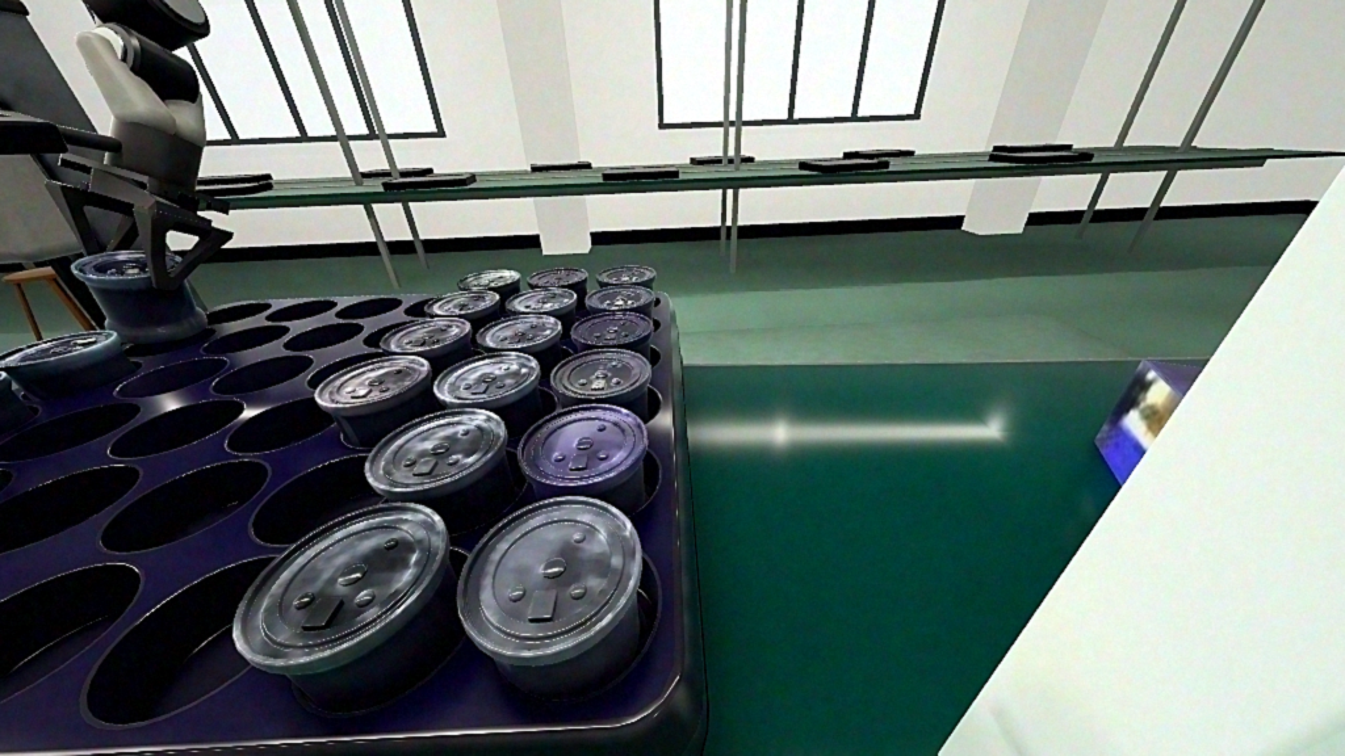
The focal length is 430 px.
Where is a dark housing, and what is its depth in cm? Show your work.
Location: (168, 322)
Endpoints: (115, 252), (168, 342)
Size in pixels = sqrt((168 - 115)^2 + (342 - 252)^2) = 104 px
Physical size: about 10.1 cm
Depth = focal length * physical size / size in pixels = 430 * 10.1 / 104 = 41.8 cm
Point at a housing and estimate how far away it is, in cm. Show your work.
Location: (539, 624)
Endpoints: (458, 607), (637, 591)
Size in pixels = sqrt((637 - 458)^2 + (607 - 591)^2) = 180 px
Physical size: about 6.6 cm
Depth = focal length * physical size / size in pixels = 430 * 6.6 / 180 = 15.8 cm
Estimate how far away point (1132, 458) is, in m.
0.38
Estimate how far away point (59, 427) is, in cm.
34.1
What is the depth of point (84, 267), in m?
0.40
